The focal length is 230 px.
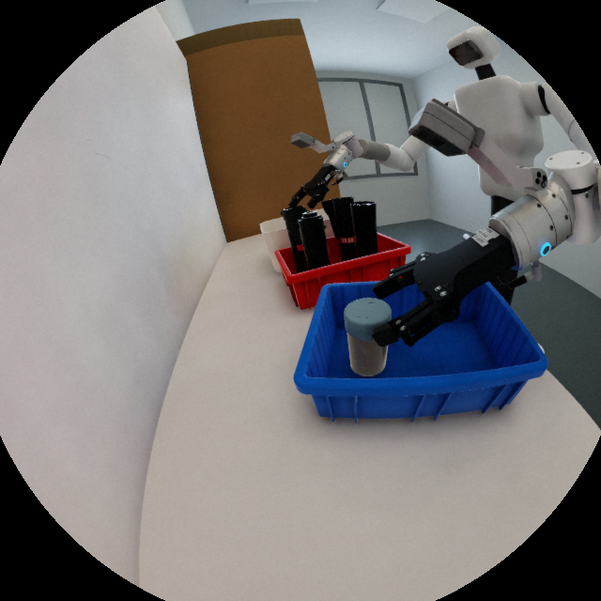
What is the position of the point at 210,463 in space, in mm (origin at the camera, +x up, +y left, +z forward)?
(-168, 93, 180)

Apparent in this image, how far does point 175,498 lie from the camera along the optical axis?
0.461ft

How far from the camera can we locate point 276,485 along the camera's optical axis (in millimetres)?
156

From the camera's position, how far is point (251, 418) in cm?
22.8

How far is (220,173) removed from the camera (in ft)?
3.021

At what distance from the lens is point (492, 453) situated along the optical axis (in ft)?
0.402

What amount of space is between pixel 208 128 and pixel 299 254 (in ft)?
2.986

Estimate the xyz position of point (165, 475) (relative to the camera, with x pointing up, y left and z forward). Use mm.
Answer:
(-190, 146, 163)

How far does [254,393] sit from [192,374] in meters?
0.115

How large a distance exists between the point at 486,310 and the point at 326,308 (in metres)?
0.222

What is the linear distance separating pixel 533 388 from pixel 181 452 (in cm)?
41.8

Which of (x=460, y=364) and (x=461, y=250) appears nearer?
(x=461, y=250)

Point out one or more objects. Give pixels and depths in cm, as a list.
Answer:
- blue-lidded container (367, 365): 23.4 cm

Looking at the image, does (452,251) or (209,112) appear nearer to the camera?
(452,251)

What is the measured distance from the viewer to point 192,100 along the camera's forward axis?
0.694 meters

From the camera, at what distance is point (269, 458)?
18.2 cm

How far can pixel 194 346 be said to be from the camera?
36.6 centimetres

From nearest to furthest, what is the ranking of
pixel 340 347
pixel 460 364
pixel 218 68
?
pixel 460 364 < pixel 340 347 < pixel 218 68
